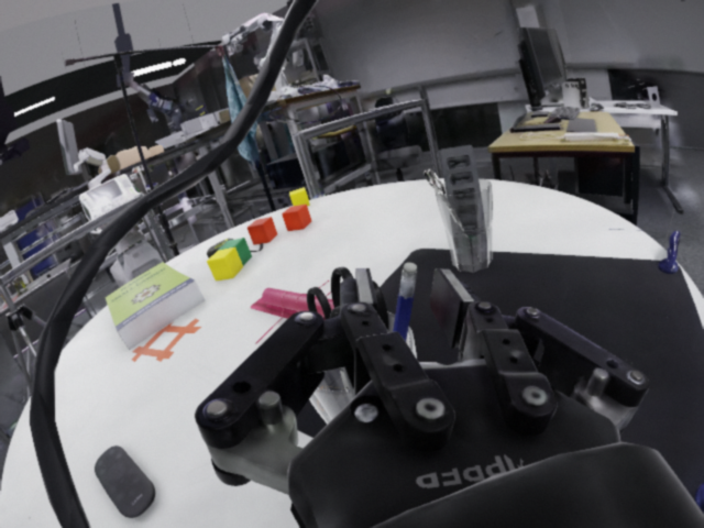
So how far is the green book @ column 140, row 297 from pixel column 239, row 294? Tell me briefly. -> roughly 223 millimeters
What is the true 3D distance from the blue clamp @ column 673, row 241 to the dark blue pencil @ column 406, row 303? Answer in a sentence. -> That's roughly 439 millimeters.
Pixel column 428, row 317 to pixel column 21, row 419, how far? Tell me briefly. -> Around 728 millimeters.
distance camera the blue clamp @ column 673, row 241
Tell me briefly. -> Maybe 323 millimeters.
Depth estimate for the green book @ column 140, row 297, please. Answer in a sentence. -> I'd estimate 607 millimeters.
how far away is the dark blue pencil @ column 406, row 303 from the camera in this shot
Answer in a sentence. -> That's 168 millimeters.
